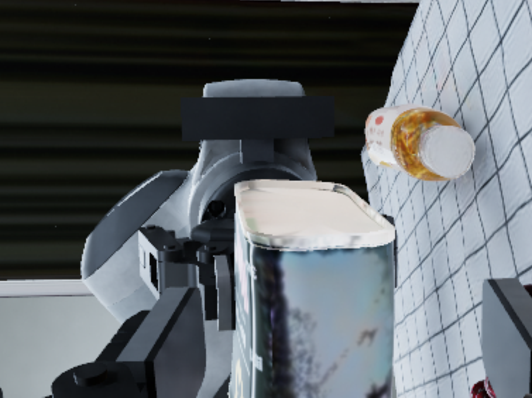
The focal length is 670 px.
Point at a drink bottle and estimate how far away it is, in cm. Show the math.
Location: (395, 146)
Edges: (407, 174), (415, 104)
Apparent span = sqrt((415 - 407)**2 + (174 - 104)**2) = 70 px
Real span ~ 5.8 cm
Distance from the camera = focal length * real span / apparent span = 670 * 5.8 / 70 = 55.5 cm
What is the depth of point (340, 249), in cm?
19.7
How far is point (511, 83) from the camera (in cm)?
43.7
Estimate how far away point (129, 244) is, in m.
0.47
